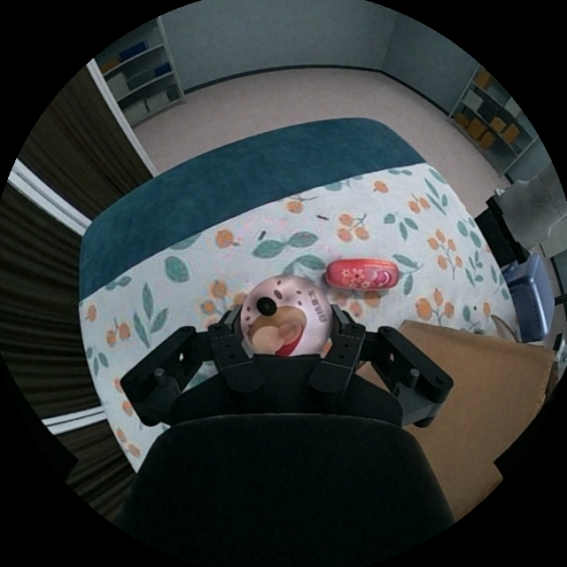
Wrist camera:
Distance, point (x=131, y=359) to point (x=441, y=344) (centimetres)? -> About 34cm.
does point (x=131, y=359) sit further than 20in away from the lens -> No.
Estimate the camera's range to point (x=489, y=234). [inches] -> About 12in.
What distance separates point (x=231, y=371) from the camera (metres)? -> About 0.06m.
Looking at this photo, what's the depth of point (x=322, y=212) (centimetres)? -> About 25cm.
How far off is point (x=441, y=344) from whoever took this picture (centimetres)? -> About 14cm.
